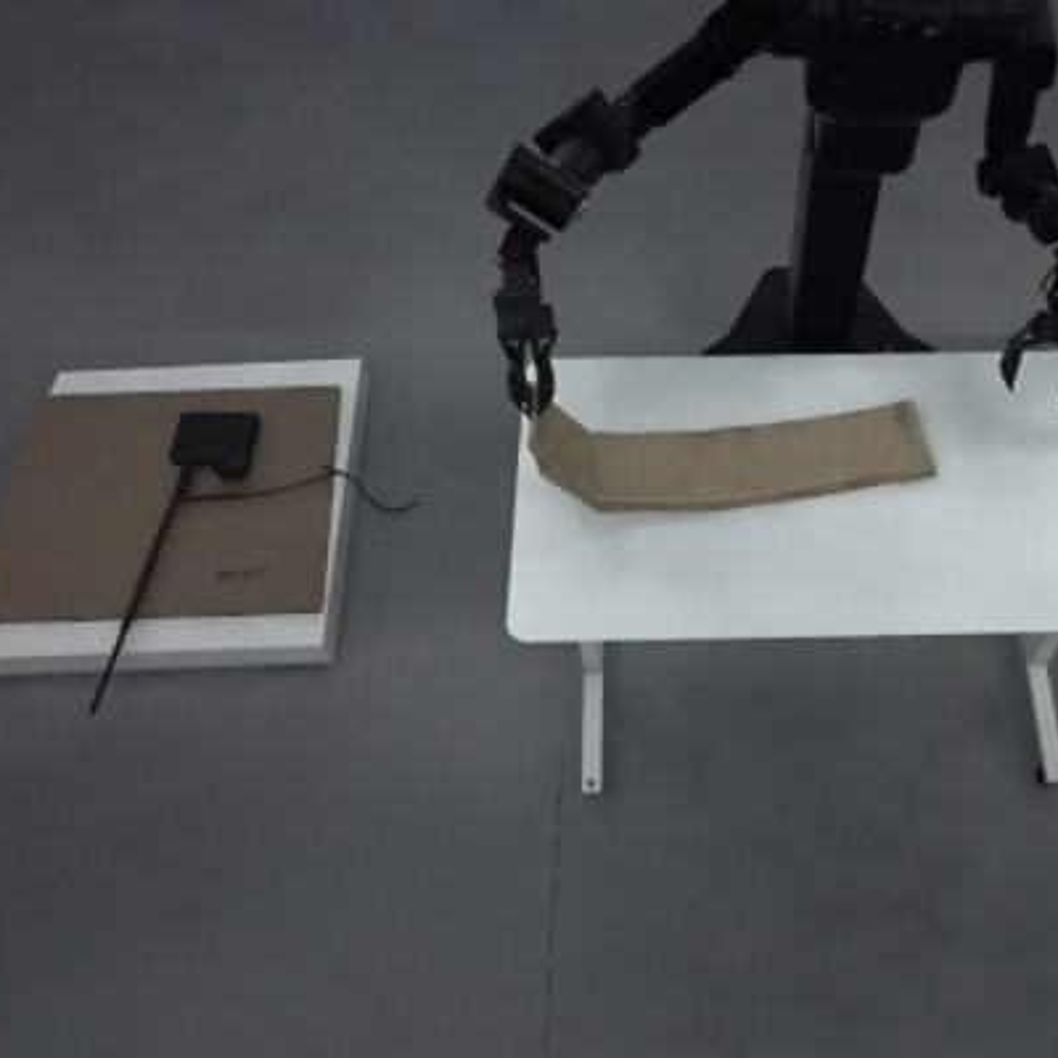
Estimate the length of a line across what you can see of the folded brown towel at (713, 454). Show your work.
Real size ≈ 72.4 cm
Edges: (526, 445), (936, 465)
Size in the image = √((936 - 526)² + (465 - 445)²) = 410 px
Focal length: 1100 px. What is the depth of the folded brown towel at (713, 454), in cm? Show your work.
Distance from the camera = focal length · real size / size in the image = 1100 · 72.4 / 410 = 194.2 cm
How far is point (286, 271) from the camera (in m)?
3.271
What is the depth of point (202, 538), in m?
2.657
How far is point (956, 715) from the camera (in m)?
2.551
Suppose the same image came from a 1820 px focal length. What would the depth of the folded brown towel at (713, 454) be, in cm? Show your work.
Distance from the camera = focal length · real size / size in the image = 1820 · 72.4 / 410 = 321.4 cm
